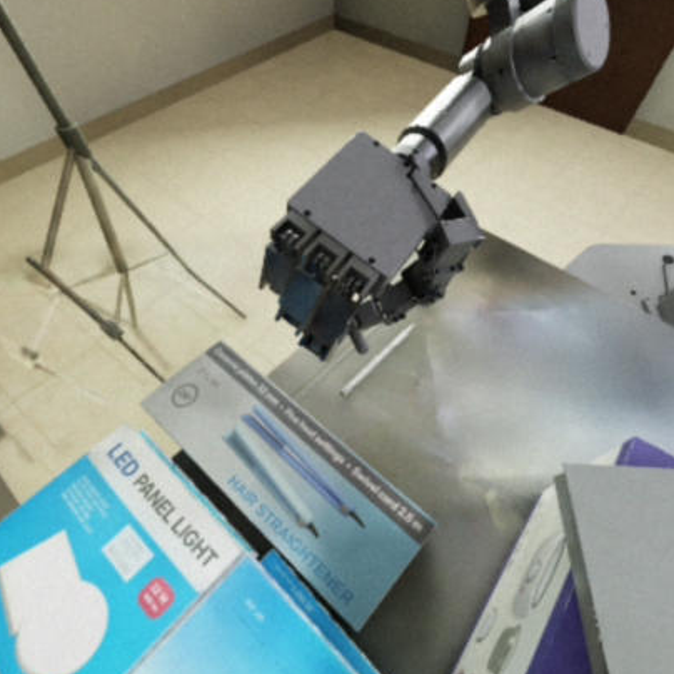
The grey hair straightener box seen at (262, 434) measures 4 inches across.
The actual length of the grey hair straightener box seen at (262, 434) is close to 11 inches.
Looking at the grey hair straightener box seen at (262, 434) and the tripod seen at (74, 149), the one further back is the tripod.
Going straight from the tripod seen at (74, 149) to the grey hair straightener box seen at (262, 434) covers 31 inches.
